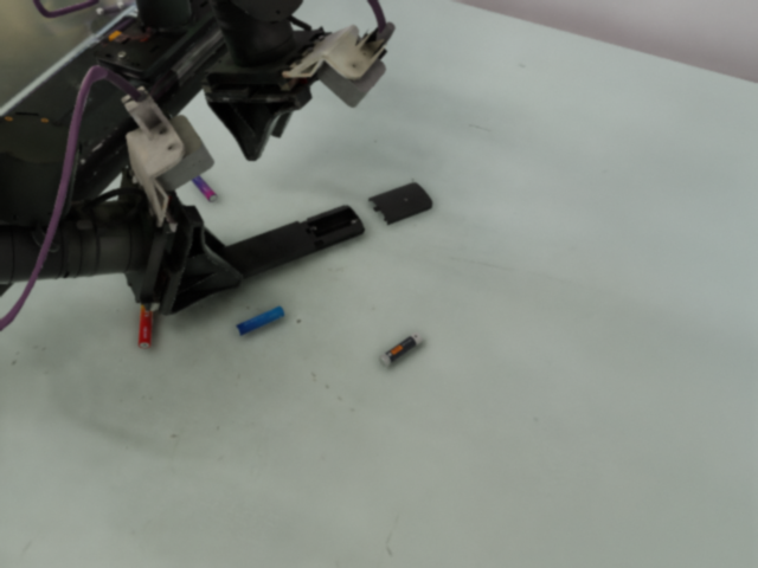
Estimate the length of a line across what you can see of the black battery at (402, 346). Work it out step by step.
Real size ≈ 4.4 cm
Endpoints: (380, 363), (420, 335)
Size in pixels = √((420 − 380)² + (363 − 335)²) = 49 px
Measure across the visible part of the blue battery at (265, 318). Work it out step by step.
Real size ≈ 4.5 cm
Endpoints: (237, 331), (284, 310)
Size in pixels = √((284 − 237)² + (331 − 310)²) = 51 px
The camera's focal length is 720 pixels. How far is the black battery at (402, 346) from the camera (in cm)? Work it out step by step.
Depth = focal length × real size ÷ size in pixels = 720 × 4.4 ÷ 49 = 64.7 cm
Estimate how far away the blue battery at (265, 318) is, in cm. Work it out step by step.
Depth = focal length × real size ÷ size in pixels = 720 × 4.5 ÷ 51 = 63.5 cm
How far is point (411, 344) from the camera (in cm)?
62.1
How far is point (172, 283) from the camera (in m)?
0.57
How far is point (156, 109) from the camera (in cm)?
51.4
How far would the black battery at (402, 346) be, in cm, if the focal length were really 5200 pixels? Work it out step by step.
Depth = focal length × real size ÷ size in pixels = 5200 × 4.4 ÷ 49 = 466.9 cm
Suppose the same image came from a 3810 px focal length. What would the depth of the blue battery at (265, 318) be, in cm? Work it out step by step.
Depth = focal length × real size ÷ size in pixels = 3810 × 4.5 ÷ 51 = 336.2 cm
